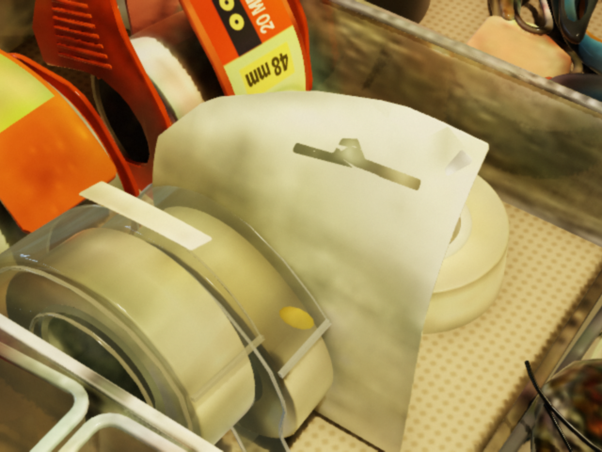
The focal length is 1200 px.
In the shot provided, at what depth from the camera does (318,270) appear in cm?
27.0

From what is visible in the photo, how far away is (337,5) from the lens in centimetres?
35.5

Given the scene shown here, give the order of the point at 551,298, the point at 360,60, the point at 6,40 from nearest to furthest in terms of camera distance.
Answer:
the point at 551,298 → the point at 360,60 → the point at 6,40

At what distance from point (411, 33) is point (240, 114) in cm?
9.5

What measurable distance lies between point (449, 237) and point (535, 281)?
0.100 meters

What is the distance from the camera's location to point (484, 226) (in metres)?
0.331

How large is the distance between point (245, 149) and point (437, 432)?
0.092m

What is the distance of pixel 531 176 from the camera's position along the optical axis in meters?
0.352

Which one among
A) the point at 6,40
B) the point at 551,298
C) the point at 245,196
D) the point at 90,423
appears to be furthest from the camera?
the point at 6,40

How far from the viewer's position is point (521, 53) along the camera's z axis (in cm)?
40.1

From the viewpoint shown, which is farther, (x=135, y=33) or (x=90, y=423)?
(x=135, y=33)

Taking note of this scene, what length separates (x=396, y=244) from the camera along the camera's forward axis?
0.256m

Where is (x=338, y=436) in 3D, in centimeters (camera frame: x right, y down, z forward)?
(0.9, 5.3, 30.4)

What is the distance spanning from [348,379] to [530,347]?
0.207 feet

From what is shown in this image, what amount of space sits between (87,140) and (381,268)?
8.5 cm

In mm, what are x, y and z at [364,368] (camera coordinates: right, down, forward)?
(15, 33, 282)

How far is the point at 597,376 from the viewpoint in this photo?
0.799 ft

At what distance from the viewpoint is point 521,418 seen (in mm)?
257

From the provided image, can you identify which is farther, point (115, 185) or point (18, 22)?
point (18, 22)

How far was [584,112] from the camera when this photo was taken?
1.074ft

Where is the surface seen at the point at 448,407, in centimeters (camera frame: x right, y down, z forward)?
(3.8, 4.7, 31.1)

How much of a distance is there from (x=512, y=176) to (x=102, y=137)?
0.399ft
